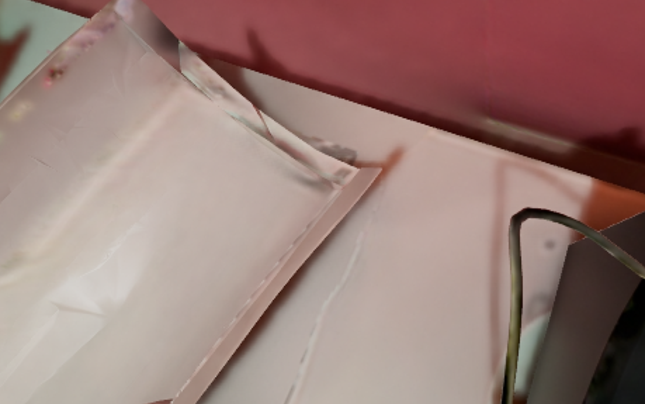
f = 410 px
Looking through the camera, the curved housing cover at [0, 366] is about 137 mm away.
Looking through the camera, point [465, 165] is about 130 mm away.
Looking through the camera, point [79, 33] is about 119 mm away.
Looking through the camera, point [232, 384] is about 126 mm away.
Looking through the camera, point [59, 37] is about 194 mm away.
